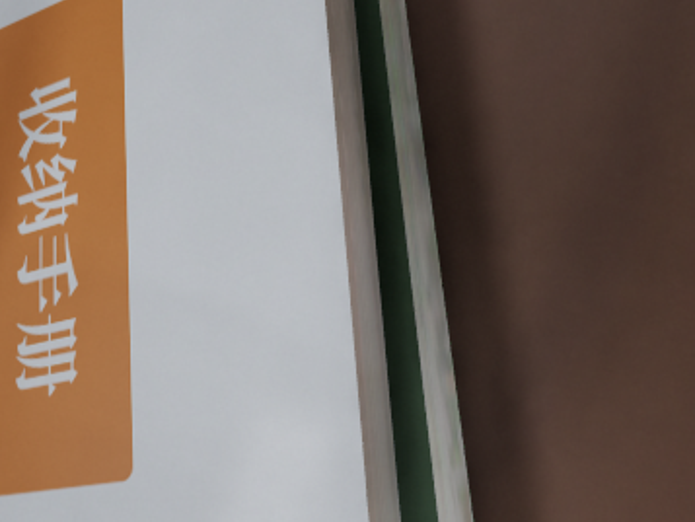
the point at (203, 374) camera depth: 7.1 inches.
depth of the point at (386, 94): 7.8 inches.
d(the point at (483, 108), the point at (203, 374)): 3.2 inches.
